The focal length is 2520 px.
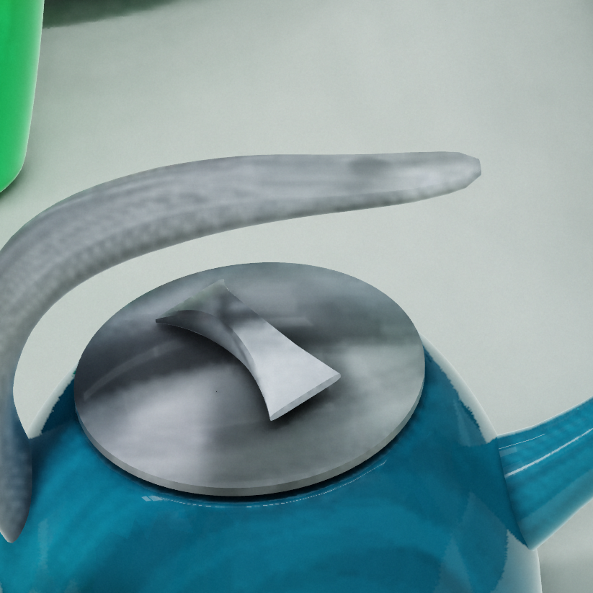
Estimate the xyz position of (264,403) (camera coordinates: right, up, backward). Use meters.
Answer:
(-0.006, -0.021, -0.489)

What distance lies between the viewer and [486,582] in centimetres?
50.3

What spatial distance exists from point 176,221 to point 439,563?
0.283ft

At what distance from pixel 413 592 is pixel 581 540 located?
98 millimetres

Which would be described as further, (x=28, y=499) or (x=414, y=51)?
(x=414, y=51)

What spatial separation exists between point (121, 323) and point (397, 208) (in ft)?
0.595

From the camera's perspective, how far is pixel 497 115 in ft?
2.360

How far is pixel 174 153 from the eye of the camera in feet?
2.324

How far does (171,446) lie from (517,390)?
0.515 feet

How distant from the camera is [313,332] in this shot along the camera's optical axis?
0.506m

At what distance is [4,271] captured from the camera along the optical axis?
1.564 ft

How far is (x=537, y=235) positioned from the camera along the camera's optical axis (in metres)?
0.672

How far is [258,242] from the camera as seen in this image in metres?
0.673

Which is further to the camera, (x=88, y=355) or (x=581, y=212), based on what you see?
(x=581, y=212)

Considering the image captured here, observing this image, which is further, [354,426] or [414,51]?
[414,51]

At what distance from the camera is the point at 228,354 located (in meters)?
0.501

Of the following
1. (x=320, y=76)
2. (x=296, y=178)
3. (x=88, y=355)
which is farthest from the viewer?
(x=320, y=76)

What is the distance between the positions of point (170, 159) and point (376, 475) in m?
0.238

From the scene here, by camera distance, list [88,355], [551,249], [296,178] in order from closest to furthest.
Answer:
[296,178] < [88,355] < [551,249]

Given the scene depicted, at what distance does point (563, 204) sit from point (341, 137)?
6.9 cm

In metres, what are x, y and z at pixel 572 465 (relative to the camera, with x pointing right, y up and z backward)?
(0.057, -0.035, -0.517)

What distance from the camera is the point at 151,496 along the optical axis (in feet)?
1.582

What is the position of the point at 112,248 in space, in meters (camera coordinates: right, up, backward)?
(-0.034, 0.009, -0.467)
